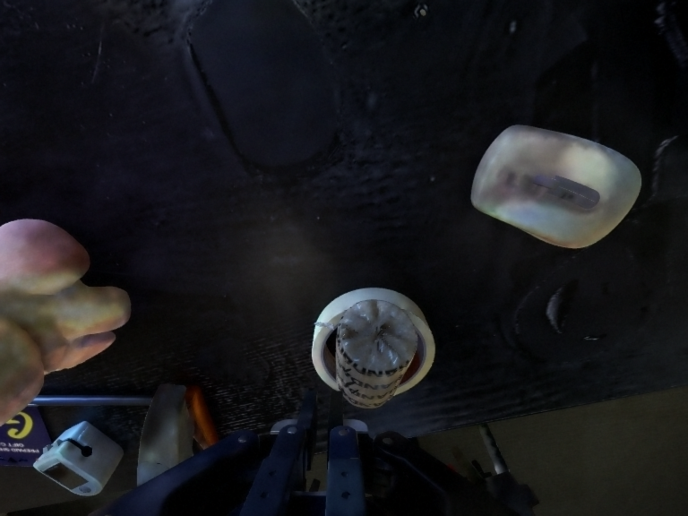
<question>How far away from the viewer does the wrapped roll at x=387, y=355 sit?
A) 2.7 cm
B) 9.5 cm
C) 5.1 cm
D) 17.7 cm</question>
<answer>D)</answer>
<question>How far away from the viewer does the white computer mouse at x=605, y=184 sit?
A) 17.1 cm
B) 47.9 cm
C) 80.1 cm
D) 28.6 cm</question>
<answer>A)</answer>
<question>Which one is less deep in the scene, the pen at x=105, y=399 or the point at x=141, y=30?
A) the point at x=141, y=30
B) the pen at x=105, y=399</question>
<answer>A)</answer>
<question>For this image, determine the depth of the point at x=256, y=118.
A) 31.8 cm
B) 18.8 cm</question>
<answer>B)</answer>
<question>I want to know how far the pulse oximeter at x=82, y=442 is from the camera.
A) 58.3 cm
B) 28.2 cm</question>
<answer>B)</answer>
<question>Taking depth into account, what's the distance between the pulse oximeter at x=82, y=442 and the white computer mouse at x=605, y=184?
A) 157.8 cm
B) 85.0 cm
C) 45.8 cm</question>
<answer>C)</answer>
